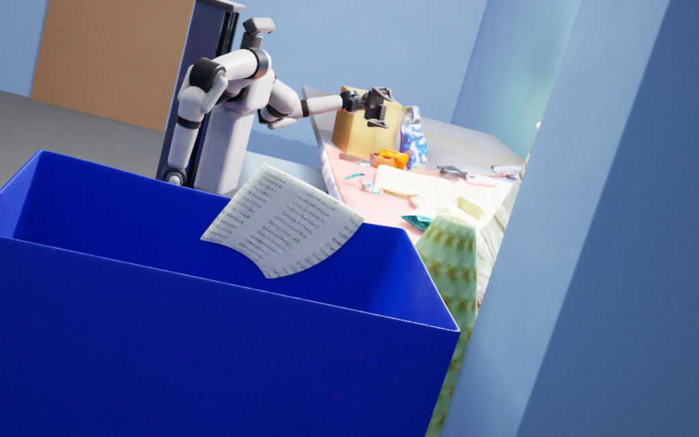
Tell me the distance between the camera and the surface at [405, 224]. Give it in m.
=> 3.23 metres.
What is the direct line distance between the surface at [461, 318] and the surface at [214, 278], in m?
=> 0.54 metres.
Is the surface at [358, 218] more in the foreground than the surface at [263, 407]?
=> Nope.
